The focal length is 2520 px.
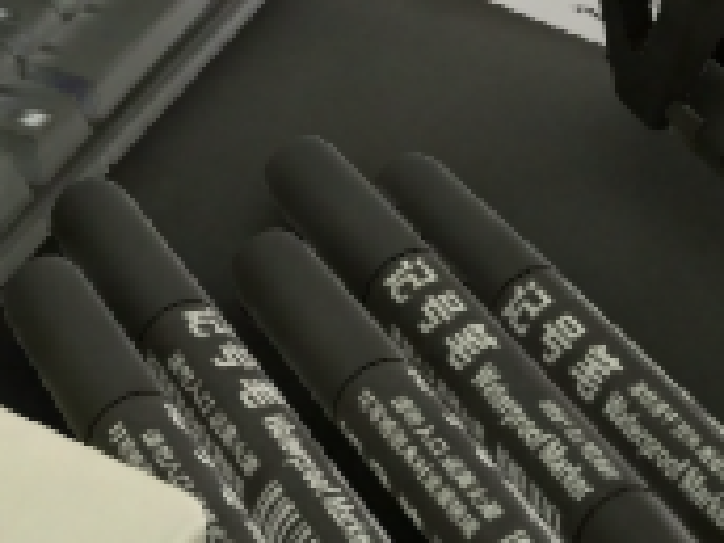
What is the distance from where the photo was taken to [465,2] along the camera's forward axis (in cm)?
52.6

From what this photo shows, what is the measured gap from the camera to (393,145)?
47.7 cm

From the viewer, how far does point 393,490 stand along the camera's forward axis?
0.385 metres

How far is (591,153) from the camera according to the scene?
0.482 metres

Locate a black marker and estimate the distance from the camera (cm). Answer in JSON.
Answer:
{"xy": [717, 124], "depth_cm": 46.5}

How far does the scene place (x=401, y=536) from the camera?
1.263ft

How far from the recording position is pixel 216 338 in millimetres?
396

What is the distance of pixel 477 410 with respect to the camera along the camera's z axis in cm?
39.7

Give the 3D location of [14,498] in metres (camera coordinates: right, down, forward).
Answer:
(-0.047, 0.031, 0.340)

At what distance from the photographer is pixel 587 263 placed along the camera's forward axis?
1.482ft
